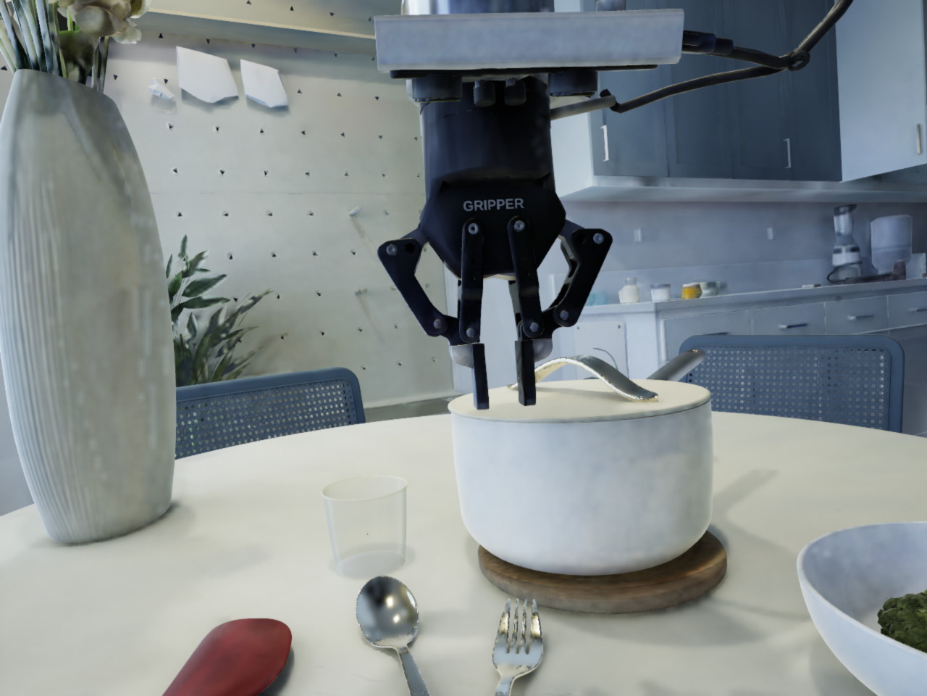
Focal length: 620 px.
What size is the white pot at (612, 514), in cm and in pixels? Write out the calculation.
Real span ≈ 18.0 cm
Edge pixels: (459, 497), (713, 483)
Span in pixels = √((713 - 459)² + (497 - 483)²) = 254 px
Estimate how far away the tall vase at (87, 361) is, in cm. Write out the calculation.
Real span ≈ 44.2 cm
Edge pixels: (67, 78), (100, 538)
Span in pixels = √((100 - 67)² + (538 - 78)²) = 461 px
Depth = focal length · real span / span in pixels = 620 · 44.2 / 461 = 59.4 cm
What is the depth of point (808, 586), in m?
0.29
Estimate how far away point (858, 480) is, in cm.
62.8
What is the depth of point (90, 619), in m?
0.43
